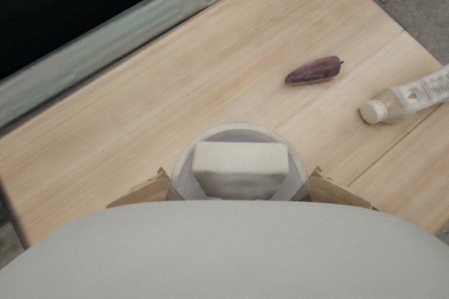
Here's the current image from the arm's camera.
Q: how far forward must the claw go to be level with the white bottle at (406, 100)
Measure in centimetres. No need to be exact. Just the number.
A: 16
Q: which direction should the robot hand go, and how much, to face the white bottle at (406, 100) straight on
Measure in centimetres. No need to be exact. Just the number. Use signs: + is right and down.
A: 27, -9
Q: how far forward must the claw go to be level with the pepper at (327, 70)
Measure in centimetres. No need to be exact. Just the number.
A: 19
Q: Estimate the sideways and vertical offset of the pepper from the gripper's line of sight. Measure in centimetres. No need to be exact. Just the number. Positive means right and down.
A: 16, -15
